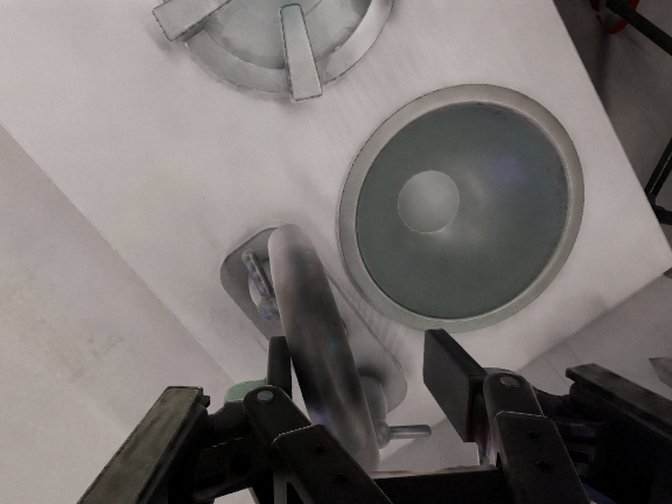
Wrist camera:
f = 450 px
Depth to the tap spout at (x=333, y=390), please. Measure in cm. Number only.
13.6
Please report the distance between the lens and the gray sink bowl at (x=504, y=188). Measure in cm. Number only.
35.0
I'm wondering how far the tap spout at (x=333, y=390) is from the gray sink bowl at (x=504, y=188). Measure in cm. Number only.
26.5
